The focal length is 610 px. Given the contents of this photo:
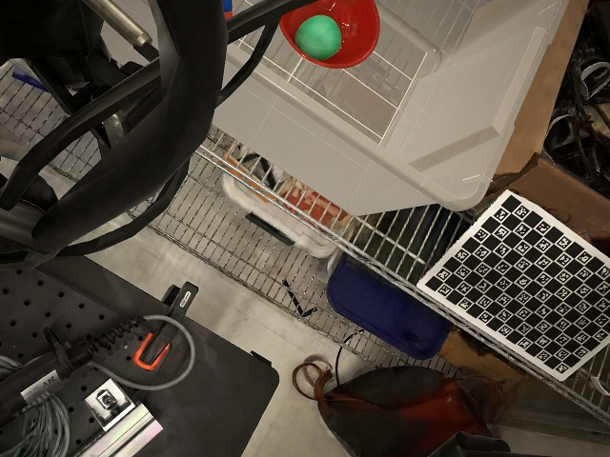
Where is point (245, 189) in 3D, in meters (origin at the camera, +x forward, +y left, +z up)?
(1.282, 0.126, 0.081)

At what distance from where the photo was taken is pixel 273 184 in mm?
1242

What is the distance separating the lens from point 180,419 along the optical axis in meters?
0.72

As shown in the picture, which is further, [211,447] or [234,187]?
[234,187]

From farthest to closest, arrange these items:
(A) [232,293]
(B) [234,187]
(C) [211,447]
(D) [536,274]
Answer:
1. (A) [232,293]
2. (B) [234,187]
3. (D) [536,274]
4. (C) [211,447]

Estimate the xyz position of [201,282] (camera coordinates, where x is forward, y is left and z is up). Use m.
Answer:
(1.512, 0.257, -0.134)

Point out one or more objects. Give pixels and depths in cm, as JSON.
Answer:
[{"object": "bag", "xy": [416, 413], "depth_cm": 136.1}]

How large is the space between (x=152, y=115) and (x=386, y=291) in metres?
1.21

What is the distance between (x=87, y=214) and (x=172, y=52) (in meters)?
0.07

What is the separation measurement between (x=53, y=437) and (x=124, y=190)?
2.022 feet

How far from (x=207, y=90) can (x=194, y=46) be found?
1.3cm

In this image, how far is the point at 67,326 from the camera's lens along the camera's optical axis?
27.06 inches

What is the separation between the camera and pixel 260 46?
299mm

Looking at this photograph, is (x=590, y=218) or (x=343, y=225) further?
(x=343, y=225)

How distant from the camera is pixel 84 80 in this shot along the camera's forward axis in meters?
0.28

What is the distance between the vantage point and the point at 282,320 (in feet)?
5.15

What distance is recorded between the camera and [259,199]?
1.29 metres

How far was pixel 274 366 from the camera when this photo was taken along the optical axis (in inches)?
60.71
